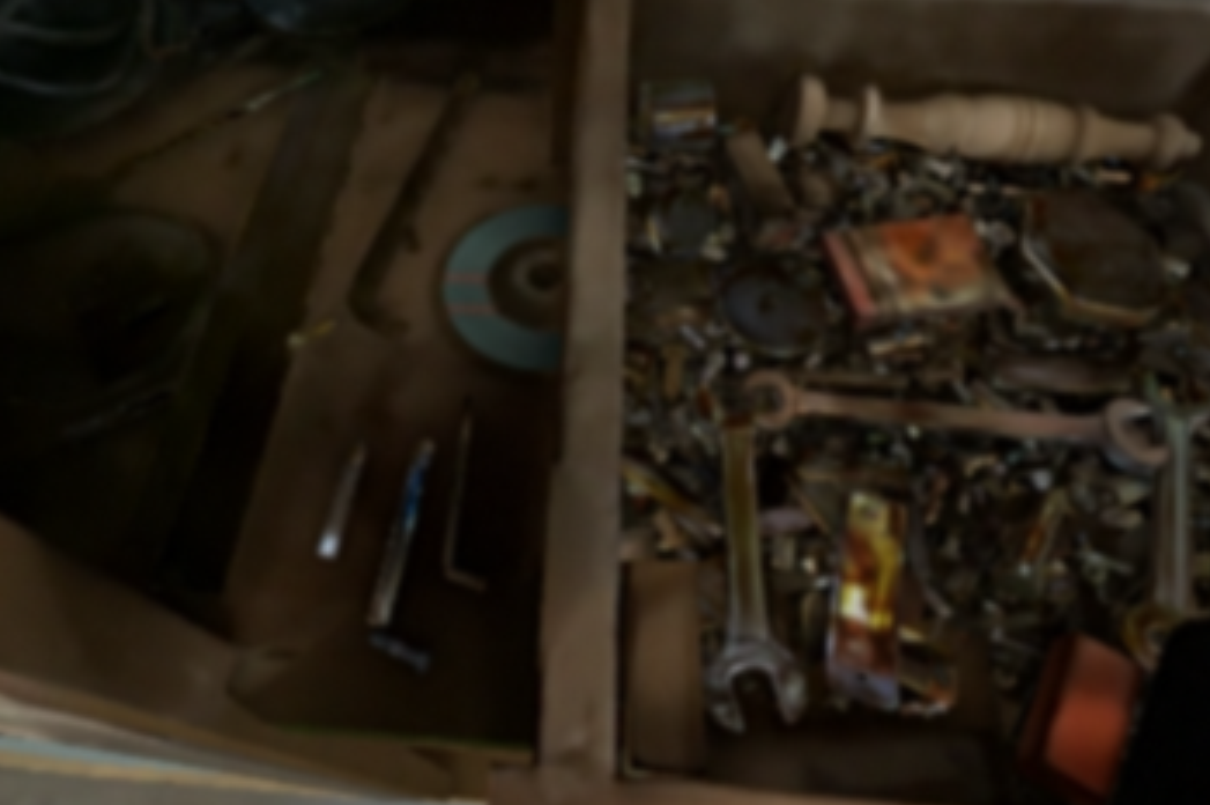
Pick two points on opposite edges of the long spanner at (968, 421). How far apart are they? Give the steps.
Physical size ~ 12.6 cm
Opposite edges: (776, 405), (1126, 435)
Apparent size = sqrt((1126 - 776)**2 + (435 - 405)**2) = 351 px
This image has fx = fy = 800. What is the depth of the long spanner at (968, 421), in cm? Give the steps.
Distance from the camera = focal length * physical size / apparent size = 800 * 12.6 / 351 = 28.7 cm
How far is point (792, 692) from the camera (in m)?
0.250
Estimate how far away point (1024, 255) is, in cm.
32.8
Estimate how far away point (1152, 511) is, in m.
0.284
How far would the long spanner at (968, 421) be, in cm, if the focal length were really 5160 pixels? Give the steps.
Distance from the camera = focal length * physical size / apparent size = 5160 * 12.6 / 351 = 185.2 cm
